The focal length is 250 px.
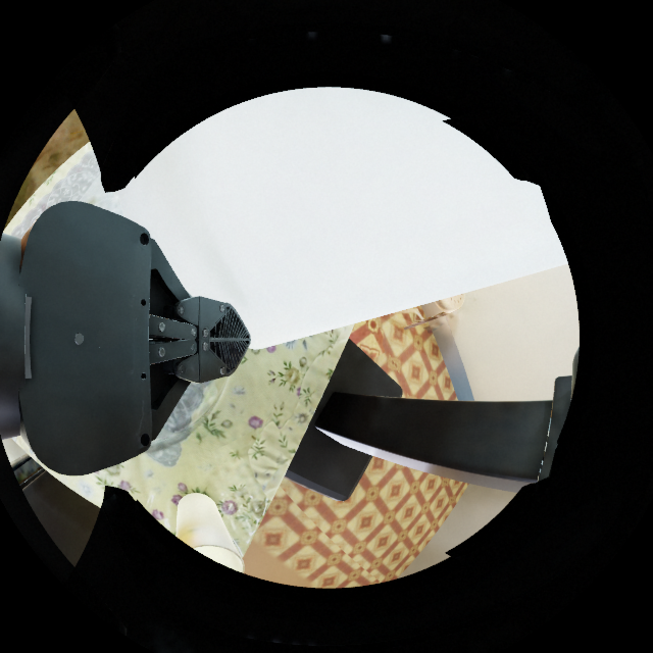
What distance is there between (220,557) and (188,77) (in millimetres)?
343

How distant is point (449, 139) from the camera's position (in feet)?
0.148

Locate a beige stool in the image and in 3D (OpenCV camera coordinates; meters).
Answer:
(455, 302), at (0.636, -0.118, 1.141)

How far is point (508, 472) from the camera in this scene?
286 millimetres

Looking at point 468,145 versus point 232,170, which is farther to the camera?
point 232,170

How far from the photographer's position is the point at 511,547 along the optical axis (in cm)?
0.8

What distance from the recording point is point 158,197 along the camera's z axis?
14.5cm

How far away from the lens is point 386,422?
23.34 inches

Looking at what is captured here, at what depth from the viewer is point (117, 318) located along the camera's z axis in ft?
0.190

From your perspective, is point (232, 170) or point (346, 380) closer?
point (232, 170)

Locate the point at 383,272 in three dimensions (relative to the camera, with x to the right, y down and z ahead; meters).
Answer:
(0.022, -0.021, 0.095)

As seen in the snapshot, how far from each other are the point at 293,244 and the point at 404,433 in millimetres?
536

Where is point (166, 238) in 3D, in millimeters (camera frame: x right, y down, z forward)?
(-149, -82, 195)

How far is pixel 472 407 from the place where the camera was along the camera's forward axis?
0.432m

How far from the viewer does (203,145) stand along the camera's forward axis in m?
0.086

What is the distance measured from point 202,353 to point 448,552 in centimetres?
13.8

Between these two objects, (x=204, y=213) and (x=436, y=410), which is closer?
(x=204, y=213)

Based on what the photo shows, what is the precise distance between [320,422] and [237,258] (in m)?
0.751
